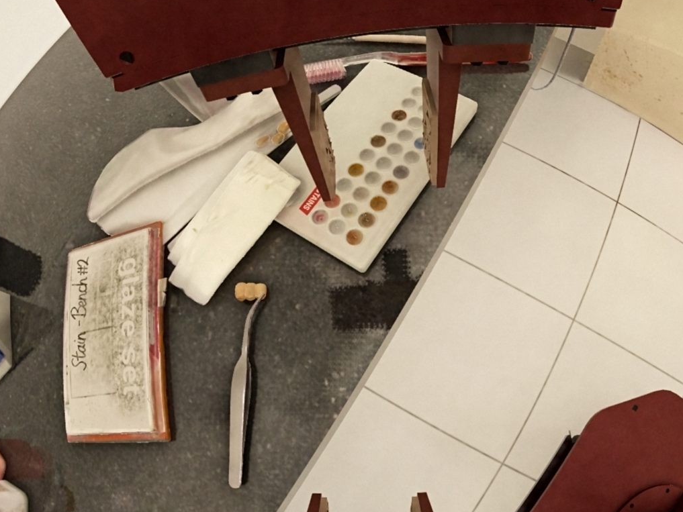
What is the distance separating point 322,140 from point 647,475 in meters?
0.844

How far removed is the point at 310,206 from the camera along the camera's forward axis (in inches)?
10.41

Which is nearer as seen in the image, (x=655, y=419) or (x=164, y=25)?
(x=164, y=25)

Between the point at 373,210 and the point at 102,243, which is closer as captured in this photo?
the point at 373,210

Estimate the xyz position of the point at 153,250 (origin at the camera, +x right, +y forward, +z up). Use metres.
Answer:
(-0.135, 0.277, 0.005)

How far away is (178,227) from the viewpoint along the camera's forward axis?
287 mm

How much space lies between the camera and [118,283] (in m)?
0.267

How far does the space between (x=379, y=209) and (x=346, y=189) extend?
2.7cm

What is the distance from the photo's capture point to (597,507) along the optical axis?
557 millimetres

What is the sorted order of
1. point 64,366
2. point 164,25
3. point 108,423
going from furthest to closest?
point 64,366 > point 108,423 > point 164,25

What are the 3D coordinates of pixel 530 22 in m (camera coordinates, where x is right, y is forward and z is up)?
(0.047, 0.088, 0.061)

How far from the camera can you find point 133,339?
25.0cm

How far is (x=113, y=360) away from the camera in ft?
0.810

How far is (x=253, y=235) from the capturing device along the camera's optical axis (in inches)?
10.29

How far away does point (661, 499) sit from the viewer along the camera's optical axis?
0.521m

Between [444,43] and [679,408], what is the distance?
0.873 m

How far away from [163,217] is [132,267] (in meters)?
0.045
